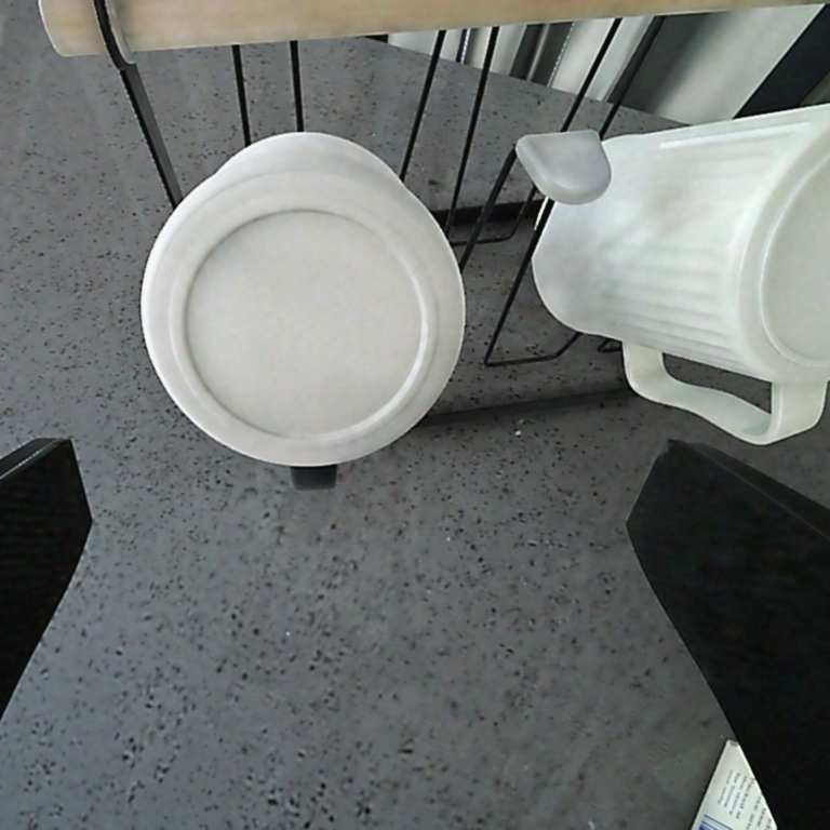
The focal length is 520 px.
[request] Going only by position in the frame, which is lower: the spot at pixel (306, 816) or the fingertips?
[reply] the spot at pixel (306, 816)
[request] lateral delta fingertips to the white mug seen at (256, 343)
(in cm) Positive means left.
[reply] 2.7
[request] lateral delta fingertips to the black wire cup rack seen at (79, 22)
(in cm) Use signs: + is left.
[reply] 6.8
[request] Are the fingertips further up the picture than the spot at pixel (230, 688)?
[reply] yes
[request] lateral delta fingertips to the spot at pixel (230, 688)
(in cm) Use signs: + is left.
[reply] 5.4
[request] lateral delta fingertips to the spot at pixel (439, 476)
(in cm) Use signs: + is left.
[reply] -4.6
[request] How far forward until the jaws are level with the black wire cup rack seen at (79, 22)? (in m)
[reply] 0.085
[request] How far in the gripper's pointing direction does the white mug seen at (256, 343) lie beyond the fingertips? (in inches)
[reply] 2.1
